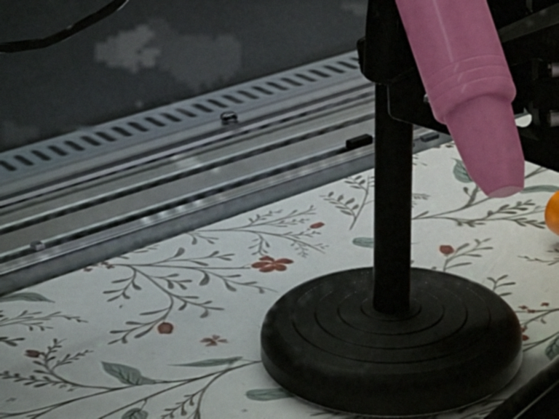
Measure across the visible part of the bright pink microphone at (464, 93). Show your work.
Actual span ≈ 3.2 cm
Edge pixels: (431, 105), (512, 78)
Apparent span = √((512 - 431)² + (105 - 78)²) = 85 px
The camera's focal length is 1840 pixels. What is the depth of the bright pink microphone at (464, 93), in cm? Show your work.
Depth = focal length × actual span / apparent span = 1840 × 3.2 / 85 = 69.3 cm
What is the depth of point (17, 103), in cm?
109.6
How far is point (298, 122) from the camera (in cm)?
106.5
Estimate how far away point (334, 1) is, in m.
1.262
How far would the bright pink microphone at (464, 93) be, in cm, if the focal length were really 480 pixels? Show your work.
Depth = focal length × actual span / apparent span = 480 × 3.2 / 85 = 18.1 cm
